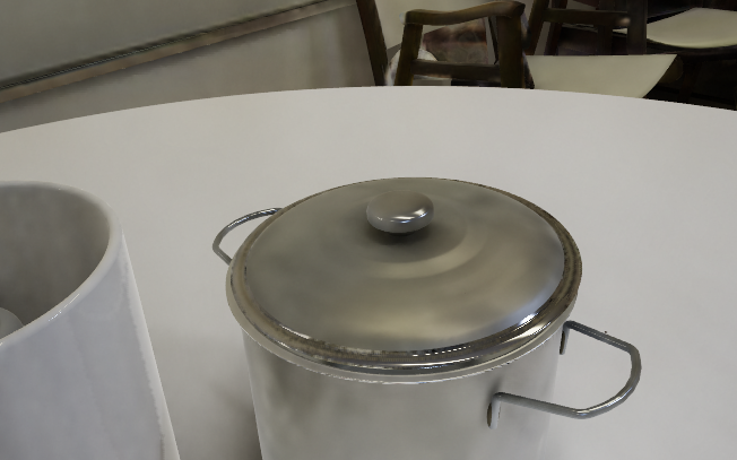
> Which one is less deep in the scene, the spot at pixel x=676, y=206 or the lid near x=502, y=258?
the lid near x=502, y=258
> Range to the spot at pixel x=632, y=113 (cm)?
46.2 centimetres
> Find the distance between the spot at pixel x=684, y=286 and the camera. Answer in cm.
29.6 centimetres
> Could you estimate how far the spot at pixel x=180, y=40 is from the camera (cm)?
131.8 centimetres
